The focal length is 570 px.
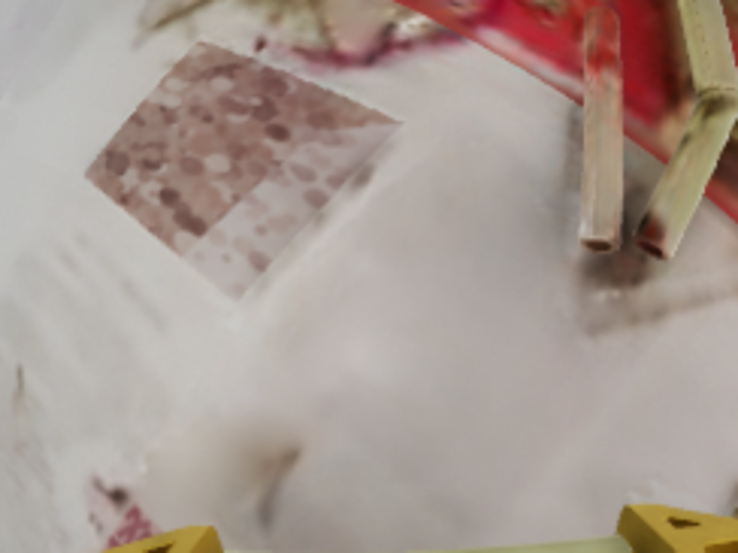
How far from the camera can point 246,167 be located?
17.4 cm

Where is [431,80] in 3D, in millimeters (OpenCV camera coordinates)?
(19, -62, 173)

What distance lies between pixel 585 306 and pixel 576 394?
2.5 centimetres

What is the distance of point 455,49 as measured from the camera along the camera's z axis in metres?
0.175

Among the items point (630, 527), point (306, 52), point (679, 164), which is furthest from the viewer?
point (306, 52)

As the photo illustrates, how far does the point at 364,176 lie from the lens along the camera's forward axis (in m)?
0.169

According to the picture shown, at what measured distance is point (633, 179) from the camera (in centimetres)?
16.1

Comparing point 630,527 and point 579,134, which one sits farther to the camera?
point 579,134

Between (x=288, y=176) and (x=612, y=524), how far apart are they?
0.141 m

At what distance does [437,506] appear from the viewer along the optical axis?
0.149m

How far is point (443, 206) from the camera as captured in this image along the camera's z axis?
0.542 ft

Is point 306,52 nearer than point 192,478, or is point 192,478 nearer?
point 192,478

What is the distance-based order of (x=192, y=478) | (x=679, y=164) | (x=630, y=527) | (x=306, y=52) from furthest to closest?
(x=306, y=52), (x=192, y=478), (x=679, y=164), (x=630, y=527)

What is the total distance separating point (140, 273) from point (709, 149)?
17.1 cm

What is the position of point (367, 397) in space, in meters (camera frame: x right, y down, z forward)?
(0.000, 0.034, 0.157)

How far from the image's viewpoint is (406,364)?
15.8 cm

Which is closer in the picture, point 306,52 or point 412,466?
point 412,466

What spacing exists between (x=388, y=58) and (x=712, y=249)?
118mm

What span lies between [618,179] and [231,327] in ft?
0.388

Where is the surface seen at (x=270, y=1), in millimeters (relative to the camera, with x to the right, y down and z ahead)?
(-34, -98, 186)

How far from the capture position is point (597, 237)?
14.1cm

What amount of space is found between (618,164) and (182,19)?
0.155 meters

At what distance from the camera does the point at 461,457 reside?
15.1cm
